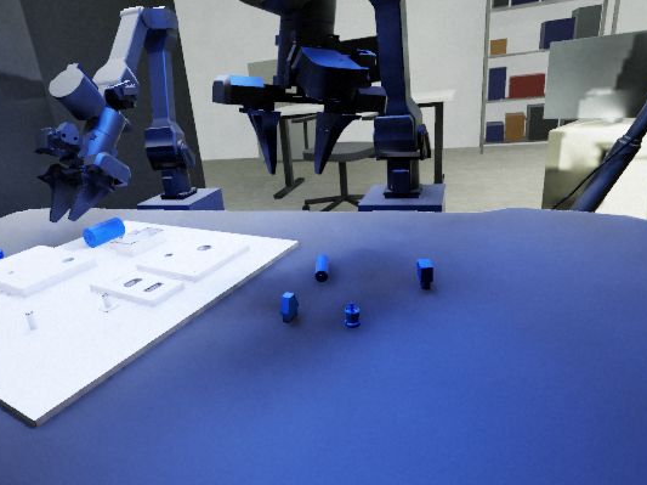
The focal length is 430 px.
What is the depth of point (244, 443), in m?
0.287
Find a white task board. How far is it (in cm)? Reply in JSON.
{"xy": [84, 321], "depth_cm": 46.1}
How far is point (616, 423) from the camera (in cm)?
26.7
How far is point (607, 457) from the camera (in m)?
0.246
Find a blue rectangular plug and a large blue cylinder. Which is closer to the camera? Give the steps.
Blue rectangular plug: pixel (426, 268), depth ~ 44.1 cm
Large blue cylinder: pixel (114, 231), depth ~ 70.5 cm
Compare the depths: 44.1 < 70.5
Answer: blue rectangular plug
